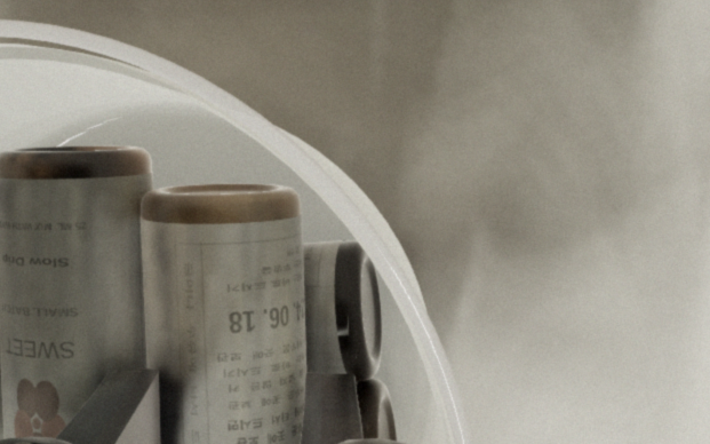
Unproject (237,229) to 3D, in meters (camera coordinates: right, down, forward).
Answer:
(-0.016, 0.001, 0.142)

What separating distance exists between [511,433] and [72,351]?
8.1 centimetres

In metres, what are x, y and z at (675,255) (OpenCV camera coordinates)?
(0.055, 0.006, 0.179)

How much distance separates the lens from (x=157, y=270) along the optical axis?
146mm

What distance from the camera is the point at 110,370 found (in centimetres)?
15.1

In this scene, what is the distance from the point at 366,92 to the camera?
0.607 feet

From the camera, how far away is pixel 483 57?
181mm

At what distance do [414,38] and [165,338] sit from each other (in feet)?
0.23

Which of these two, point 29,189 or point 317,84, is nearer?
point 29,189

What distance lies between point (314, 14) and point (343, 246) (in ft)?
0.14

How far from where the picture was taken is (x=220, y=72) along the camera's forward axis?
18.9 cm

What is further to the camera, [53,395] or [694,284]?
[694,284]

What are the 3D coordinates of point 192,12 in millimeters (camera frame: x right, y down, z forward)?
(-30, -38, 189)

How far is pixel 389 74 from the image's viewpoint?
0.603 feet

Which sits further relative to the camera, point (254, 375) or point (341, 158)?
point (341, 158)

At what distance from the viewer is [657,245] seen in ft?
0.59

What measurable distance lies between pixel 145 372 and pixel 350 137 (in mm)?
61

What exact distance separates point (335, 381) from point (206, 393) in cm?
1.8

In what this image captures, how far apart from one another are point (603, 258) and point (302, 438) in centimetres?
8.0

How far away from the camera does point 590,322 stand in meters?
0.18

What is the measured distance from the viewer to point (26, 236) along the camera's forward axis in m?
0.15
